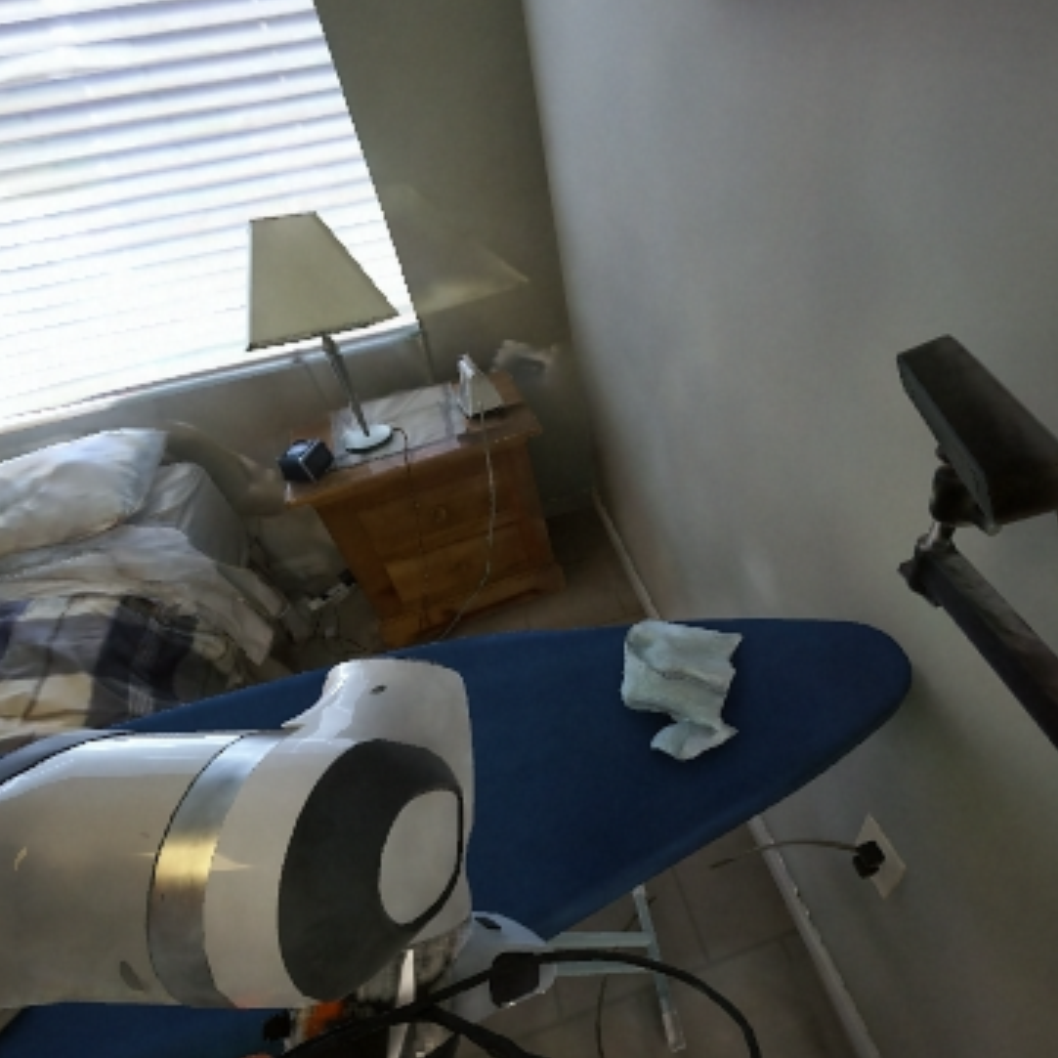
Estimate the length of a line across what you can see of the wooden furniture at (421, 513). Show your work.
Real size ≈ 38.9 cm
Edges: (366, 531), (503, 488)
Size in pixels = √((503 − 366)² + (531 − 488)²) = 144 px
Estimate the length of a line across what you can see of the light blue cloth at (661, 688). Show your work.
Real size ≈ 10.3 cm
Edges: (621, 687), (726, 690)
Size in pixels = √((726 − 621)² + (690 − 687)²) = 105 px
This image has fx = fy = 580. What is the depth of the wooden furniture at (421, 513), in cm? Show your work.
Depth = focal length × real size ÷ size in pixels = 580 × 38.9 ÷ 144 = 156.7 cm
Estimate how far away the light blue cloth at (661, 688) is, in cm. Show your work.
Depth = focal length × real size ÷ size in pixels = 580 × 10.3 ÷ 105 = 56.9 cm
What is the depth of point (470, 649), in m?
0.668
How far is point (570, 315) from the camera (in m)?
1.764
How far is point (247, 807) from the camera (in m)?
0.195
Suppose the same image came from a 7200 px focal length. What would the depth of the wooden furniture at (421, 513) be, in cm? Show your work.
Depth = focal length × real size ÷ size in pixels = 7200 × 38.9 ÷ 144 = 1945.0 cm
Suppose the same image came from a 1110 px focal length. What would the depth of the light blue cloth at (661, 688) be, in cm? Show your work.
Depth = focal length × real size ÷ size in pixels = 1110 × 10.3 ÷ 105 = 108.9 cm
